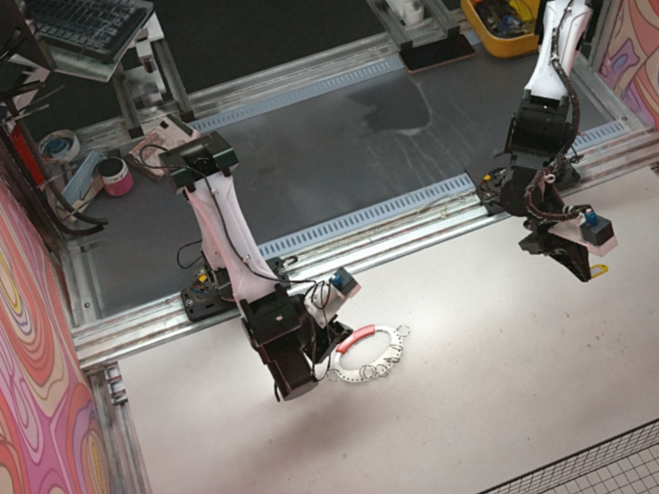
What distance separates pixel 344,125 from the camera? Round it. Don't use digits.
one hundred sixty-five centimetres
The phone at 429,59 to pixel 637,242, how far? Round it. Don't use digits.
sixty-two centimetres
Find the distance between pixel 442,54 and pixel 582,431. Round it. Don't use digits.
ninety-one centimetres
Please compute the straight-line distance between pixel 185,205 and pixel 344,125. Round it. Don't use digits.
thirty-eight centimetres
depth from camera for pixel 582,431
Round it. Don't use digits.
one hundred twenty-two centimetres
Which is nearer to us in this shot, pixel 637,242 or the phone at 429,59?
pixel 637,242
which is nearer, pixel 287,207 or pixel 226,149
pixel 226,149
What is the depth value of pixel 185,205? Round it. Don't use digits.
one hundred fifty-five centimetres
